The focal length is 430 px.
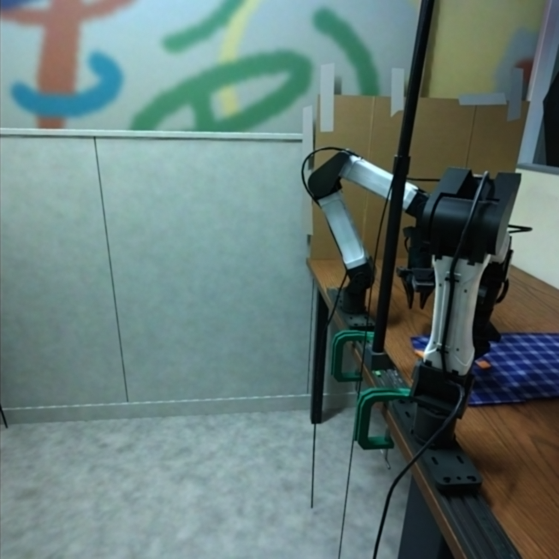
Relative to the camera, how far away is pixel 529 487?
0.655 meters

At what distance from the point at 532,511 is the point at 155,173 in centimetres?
142.9

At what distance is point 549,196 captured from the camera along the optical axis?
1.480 m

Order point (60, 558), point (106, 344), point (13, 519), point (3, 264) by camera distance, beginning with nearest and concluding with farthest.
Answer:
point (60, 558), point (13, 519), point (3, 264), point (106, 344)

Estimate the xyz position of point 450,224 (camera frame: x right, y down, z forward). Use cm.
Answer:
(21.1, -6.9, 52.7)

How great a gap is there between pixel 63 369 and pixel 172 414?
49.9 centimetres

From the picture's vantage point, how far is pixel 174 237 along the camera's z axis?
5.362 ft

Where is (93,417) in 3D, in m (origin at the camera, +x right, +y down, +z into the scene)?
(-0.819, 0.608, 1.874)

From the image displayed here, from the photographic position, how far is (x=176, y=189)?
1572 mm

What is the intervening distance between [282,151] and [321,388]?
987 mm

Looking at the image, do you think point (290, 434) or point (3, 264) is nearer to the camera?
point (3, 264)

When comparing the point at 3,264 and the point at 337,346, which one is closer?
the point at 337,346

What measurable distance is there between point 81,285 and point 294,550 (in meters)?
1.207

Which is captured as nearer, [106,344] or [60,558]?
[60,558]

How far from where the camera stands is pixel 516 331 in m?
1.144

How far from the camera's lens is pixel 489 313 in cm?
78.6

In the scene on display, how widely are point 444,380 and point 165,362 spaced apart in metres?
1.407

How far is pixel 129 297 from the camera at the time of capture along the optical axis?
1.700 m

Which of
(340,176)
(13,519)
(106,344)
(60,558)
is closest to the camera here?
(340,176)

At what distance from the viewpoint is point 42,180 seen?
1513mm

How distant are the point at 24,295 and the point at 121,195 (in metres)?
0.558

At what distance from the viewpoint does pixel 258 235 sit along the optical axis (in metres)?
1.665

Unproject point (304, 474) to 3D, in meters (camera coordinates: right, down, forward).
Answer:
(0.096, 0.739, 1.620)
